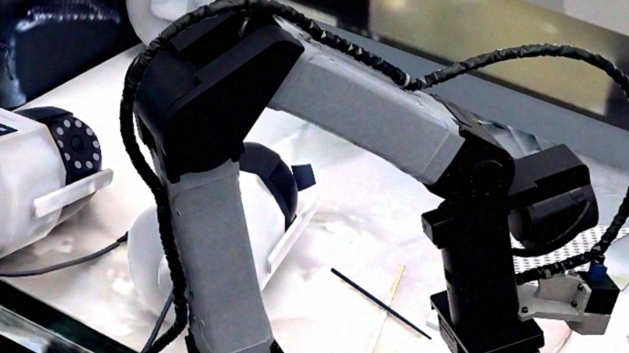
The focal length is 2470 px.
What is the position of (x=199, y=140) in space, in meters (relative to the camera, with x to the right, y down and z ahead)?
(-0.083, -0.026, 1.793)

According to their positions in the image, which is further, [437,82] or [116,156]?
[116,156]

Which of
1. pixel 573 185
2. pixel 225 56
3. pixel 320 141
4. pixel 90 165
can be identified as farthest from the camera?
pixel 320 141

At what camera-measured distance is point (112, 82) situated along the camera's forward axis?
266.4 cm

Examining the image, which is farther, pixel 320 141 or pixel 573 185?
pixel 320 141

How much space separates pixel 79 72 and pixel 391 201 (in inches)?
16.44

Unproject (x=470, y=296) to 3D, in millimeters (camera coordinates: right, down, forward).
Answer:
(126, 97, 1994)

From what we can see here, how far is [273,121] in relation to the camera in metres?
2.604

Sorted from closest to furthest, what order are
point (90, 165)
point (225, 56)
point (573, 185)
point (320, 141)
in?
point (225, 56) < point (573, 185) < point (90, 165) < point (320, 141)

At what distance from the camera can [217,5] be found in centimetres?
177.1

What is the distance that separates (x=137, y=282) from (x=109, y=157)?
301mm

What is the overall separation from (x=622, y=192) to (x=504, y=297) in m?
0.538

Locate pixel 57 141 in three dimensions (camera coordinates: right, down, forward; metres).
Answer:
(-0.246, -0.034, 2.360)

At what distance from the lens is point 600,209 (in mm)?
2476

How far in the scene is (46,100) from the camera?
8.602 ft

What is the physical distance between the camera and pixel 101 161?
2.402 meters

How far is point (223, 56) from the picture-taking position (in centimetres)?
179.2

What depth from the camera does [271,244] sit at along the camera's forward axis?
2239 millimetres

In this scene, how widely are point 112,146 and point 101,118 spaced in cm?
6.1

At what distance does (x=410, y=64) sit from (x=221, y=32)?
2.484ft

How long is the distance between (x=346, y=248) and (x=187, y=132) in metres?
0.625

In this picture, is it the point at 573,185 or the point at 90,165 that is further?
the point at 90,165

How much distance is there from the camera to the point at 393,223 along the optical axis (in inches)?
95.88
